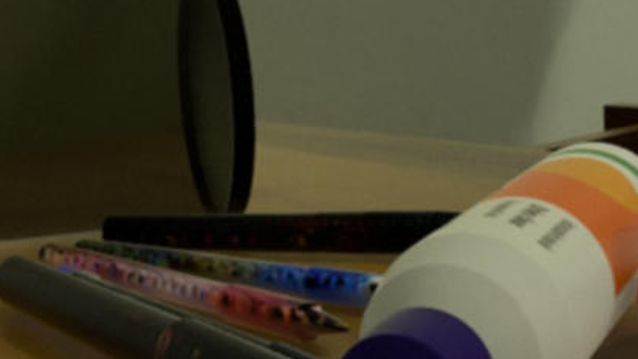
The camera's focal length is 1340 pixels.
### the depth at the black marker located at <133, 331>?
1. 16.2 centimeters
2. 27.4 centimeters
2.

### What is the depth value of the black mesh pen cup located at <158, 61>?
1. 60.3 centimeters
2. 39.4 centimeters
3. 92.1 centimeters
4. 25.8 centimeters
2.

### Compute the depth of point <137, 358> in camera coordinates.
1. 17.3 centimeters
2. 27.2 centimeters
2.

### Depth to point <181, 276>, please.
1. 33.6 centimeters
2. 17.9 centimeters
1.

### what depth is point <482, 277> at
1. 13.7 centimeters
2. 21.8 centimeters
2.

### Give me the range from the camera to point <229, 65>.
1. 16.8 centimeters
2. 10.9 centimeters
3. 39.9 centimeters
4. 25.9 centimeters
3.

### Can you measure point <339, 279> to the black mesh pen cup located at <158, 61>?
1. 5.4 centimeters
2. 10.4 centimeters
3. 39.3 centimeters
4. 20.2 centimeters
2.

